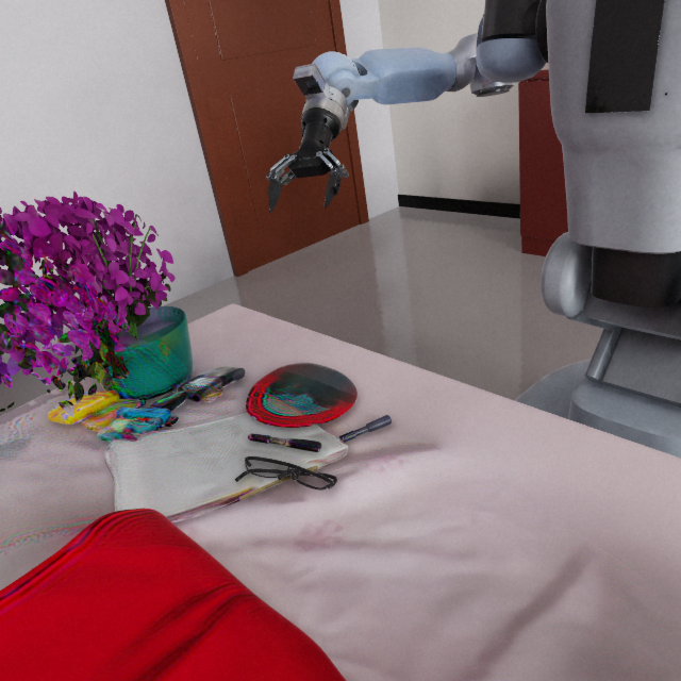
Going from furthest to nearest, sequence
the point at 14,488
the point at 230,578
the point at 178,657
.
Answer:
the point at 14,488 > the point at 230,578 > the point at 178,657

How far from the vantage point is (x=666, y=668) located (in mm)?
458

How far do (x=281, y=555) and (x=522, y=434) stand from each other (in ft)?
1.112

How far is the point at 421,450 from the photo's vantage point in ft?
2.448

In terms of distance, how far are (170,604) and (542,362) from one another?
1566mm

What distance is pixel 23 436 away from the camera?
936 millimetres

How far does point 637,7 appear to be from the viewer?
656mm

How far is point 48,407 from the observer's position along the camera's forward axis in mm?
1017

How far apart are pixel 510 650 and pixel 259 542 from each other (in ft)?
0.938

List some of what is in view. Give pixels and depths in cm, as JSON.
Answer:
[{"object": "dark slim stick", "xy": [382, 419], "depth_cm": 79.8}, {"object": "black eyeglasses", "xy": [313, 480], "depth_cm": 70.5}, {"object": "small multicolored toy", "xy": [123, 428], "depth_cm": 88.7}]

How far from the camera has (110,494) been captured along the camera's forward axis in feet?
2.492

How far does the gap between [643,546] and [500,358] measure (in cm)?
136.8

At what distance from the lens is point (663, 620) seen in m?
0.493

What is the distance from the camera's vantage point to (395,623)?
53.6 cm

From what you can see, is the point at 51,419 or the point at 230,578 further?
the point at 51,419

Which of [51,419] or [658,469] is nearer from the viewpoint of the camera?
[658,469]

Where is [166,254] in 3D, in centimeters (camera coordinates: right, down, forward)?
(-32.4, -16.0, 108.1)

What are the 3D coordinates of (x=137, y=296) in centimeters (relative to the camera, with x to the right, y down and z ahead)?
(-35.3, -7.7, 100.8)
